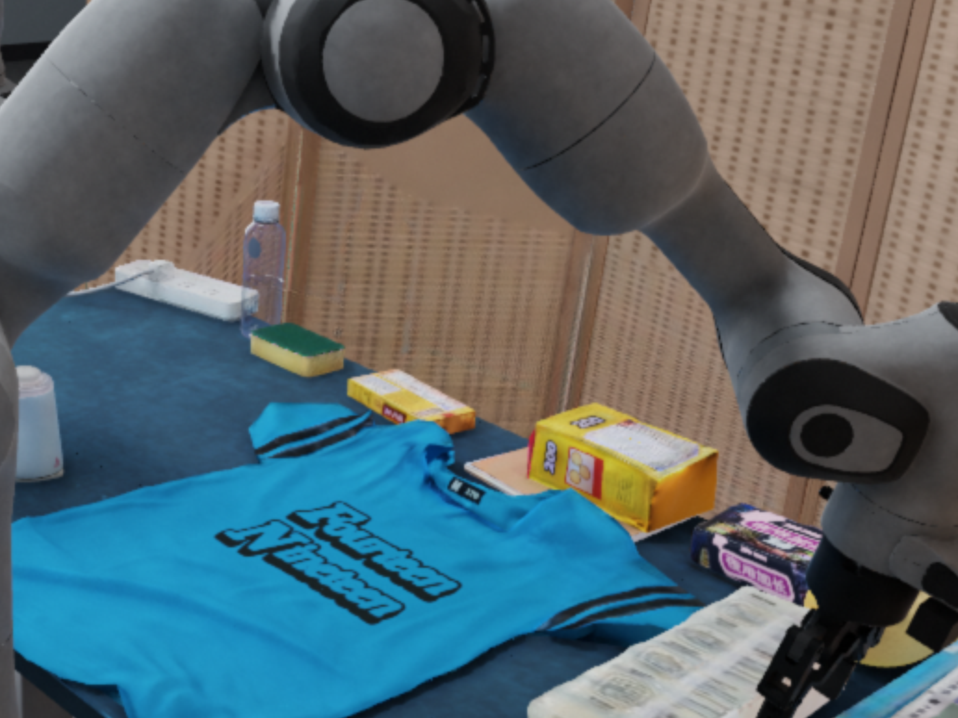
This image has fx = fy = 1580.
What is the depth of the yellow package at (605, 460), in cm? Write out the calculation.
Actual size ≈ 19.7 cm
Endpoints: (533, 432), (714, 504)
Size in the image = √((714 - 533)² + (504 - 432)²) = 195 px
Distance from the camera = focal length · actual size / size in the image = 1580 · 19.7 / 195 = 159.6 cm
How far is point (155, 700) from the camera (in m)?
1.25
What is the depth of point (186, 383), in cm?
189.0
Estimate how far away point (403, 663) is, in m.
1.33
